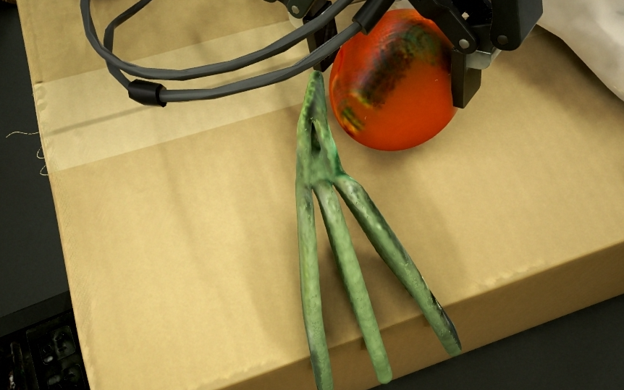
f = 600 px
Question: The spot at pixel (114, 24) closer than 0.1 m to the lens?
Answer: No.

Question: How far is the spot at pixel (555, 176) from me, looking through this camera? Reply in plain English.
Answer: The spot at pixel (555, 176) has a depth from the camera of 0.351 m.

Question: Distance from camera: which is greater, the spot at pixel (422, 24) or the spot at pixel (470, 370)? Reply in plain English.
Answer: Measured from the camera, the farther of the spot at pixel (422, 24) and the spot at pixel (470, 370) is the spot at pixel (470, 370).

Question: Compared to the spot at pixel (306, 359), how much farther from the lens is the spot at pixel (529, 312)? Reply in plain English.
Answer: The spot at pixel (529, 312) is farther from the camera than the spot at pixel (306, 359) by 0.153 m.

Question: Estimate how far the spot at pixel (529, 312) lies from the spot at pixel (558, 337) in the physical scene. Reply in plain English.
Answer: From the spot at pixel (558, 337) to the spot at pixel (529, 312) it is 0.131 m.

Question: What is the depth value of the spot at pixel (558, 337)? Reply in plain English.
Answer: From the lens, the spot at pixel (558, 337) is about 0.573 m away.

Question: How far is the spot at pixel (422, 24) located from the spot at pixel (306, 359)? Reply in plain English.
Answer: Straight-line distance, the spot at pixel (422, 24) to the spot at pixel (306, 359): 0.183 m.

